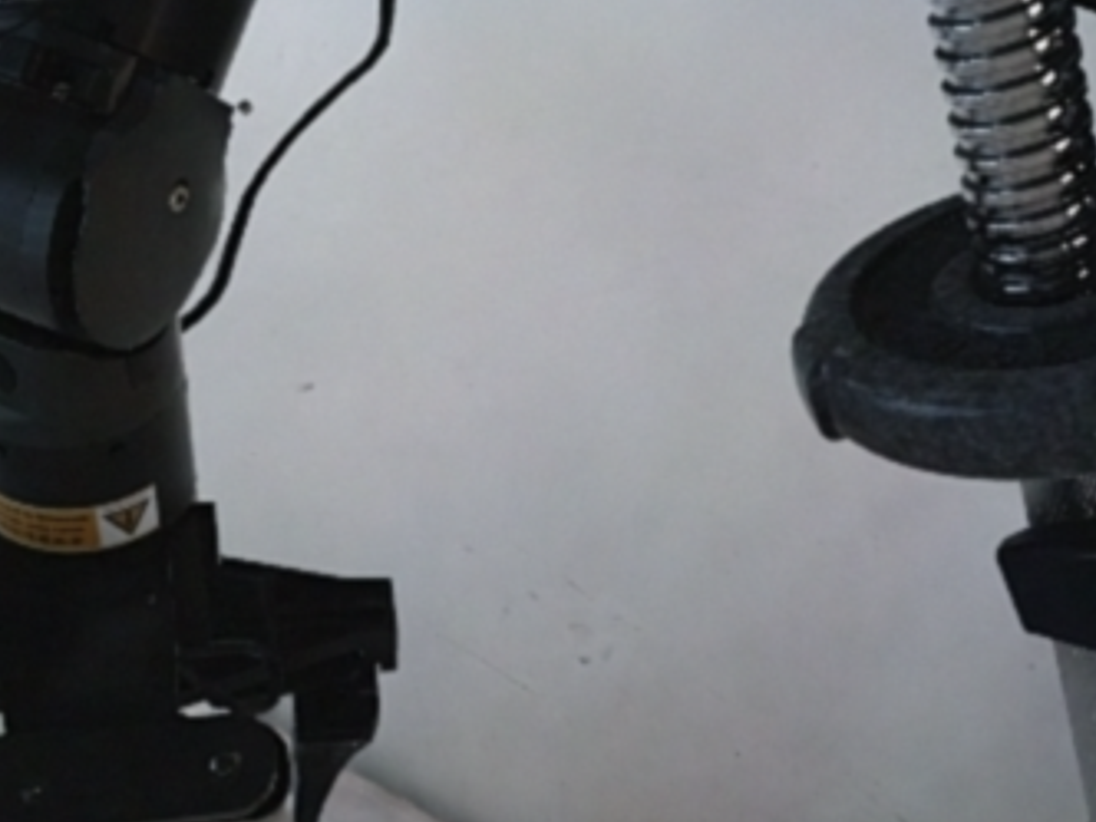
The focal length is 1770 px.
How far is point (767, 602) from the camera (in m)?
0.62
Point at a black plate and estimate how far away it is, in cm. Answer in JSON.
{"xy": [902, 368], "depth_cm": 31.2}
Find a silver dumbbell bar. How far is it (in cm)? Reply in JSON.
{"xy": [1061, 249], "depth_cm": 31.2}
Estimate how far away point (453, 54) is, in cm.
78.0
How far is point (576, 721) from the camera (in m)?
0.61
